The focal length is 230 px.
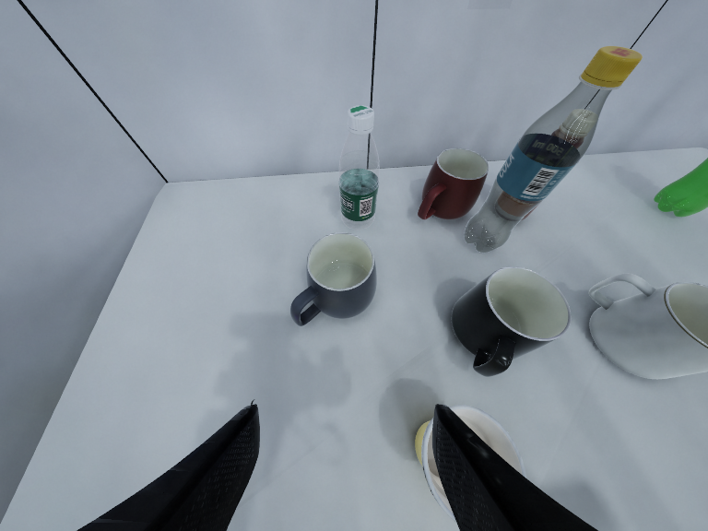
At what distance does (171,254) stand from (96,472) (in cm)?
26.8

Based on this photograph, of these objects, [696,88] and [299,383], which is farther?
[696,88]

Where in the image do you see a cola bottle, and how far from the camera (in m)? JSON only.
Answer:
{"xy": [527, 161], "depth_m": 0.249}

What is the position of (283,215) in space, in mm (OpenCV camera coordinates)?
(-127, -90, 422)

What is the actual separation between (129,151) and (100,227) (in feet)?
0.452

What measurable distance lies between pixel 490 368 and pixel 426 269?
0.164m

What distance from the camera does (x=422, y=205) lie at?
37.0 centimetres

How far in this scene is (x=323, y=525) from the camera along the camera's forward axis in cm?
21.8

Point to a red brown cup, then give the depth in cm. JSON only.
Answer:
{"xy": [465, 184], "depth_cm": 34.8}

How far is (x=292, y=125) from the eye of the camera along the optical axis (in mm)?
405

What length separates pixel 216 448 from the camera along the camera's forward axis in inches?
2.96

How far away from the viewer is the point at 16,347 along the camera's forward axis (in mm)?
273

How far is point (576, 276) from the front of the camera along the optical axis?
359 millimetres

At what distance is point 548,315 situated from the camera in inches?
10.36

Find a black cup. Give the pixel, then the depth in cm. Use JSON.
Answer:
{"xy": [522, 296], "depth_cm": 29.4}

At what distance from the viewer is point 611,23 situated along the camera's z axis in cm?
33.6

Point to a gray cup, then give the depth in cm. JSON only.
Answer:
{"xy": [345, 265], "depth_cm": 34.5}

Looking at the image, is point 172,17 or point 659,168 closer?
point 172,17

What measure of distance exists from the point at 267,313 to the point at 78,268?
275 mm

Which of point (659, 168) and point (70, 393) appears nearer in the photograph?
point (70, 393)

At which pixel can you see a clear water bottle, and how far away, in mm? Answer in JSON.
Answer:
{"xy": [363, 148], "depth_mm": 286}

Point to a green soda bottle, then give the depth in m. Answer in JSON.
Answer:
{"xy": [686, 194], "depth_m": 0.394}

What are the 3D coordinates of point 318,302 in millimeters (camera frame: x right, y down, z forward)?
(-43, 45, 286)
